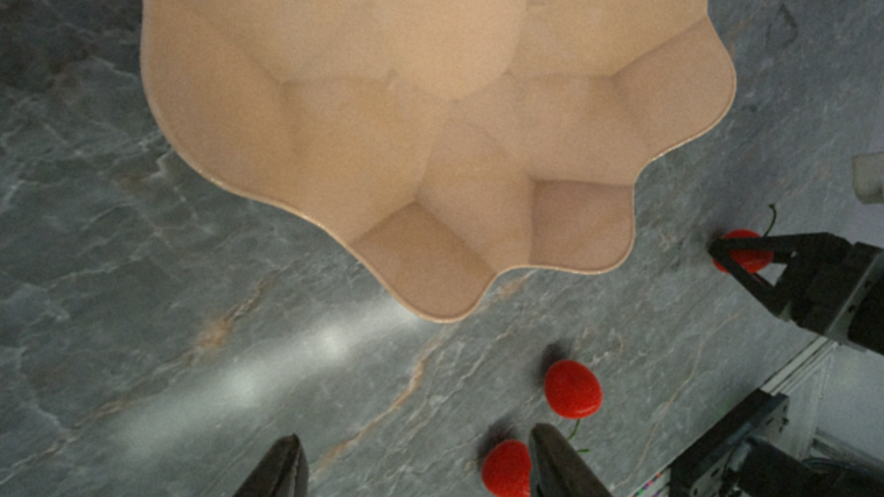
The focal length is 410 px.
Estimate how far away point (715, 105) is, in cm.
19.8
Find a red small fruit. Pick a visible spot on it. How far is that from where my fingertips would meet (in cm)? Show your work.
Where the fingertips would meet: at (413, 461), depth ≈ 9.2 cm
Red small fruit: at (570, 393), depth ≈ 27.0 cm
Ahead = object depth − fingertip depth = 27.0 − 9.2 = 17.8 cm
Right of the fingertips ≈ 9.8 cm
Down from the fingertips ≈ 5.6 cm
Straight-line distance = √(ahead² + right² + down²) = √(17.8² + 9.8² + 5.6²) = 21.1 cm
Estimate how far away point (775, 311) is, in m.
0.29
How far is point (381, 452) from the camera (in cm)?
24.3
